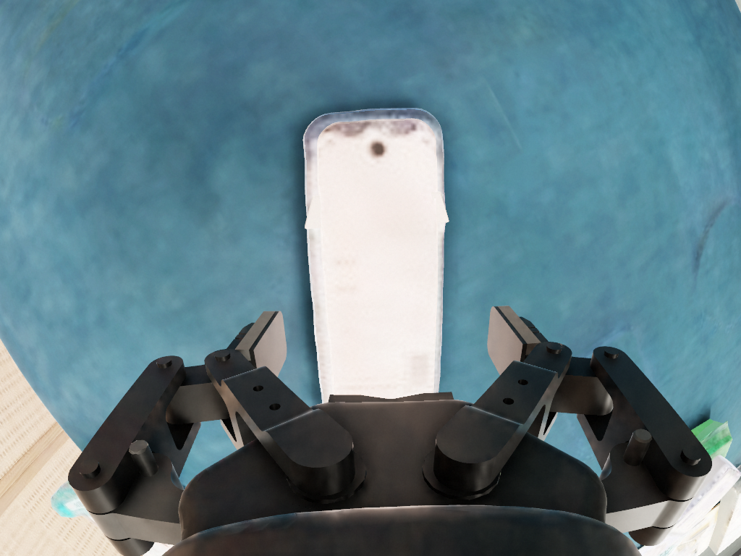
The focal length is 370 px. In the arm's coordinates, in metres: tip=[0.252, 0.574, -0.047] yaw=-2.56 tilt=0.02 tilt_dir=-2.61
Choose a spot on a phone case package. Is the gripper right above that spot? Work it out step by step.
Phone case package: at (394, 258)
Where the gripper would land: (384, 300)
Gap right in the image ≈ 0.006 m
Gap up in the image ≈ 0.021 m
Image right, in the arm's axes = (cos(yaw), sin(yaw)) = (cos(-2.56), sin(-2.56)) = (-0.836, -0.549)
Image up, in the arm's axes = (-sin(yaw), cos(yaw)) = (0.549, -0.836)
Move = gap right × image right + gap up × image up = 0.006 × (-0.836, -0.549) + 0.021 × (0.549, -0.836) = (0.007, -0.021) m
Goal = tip + move = (0.252, 0.574) + (0.007, -0.021) = (0.259, 0.553) m
Length of the move = √(0.007² + (-0.021)²) = 0.022 m
Lined up (within 0.02 m)? 0.022 ≥ 0.02, so no
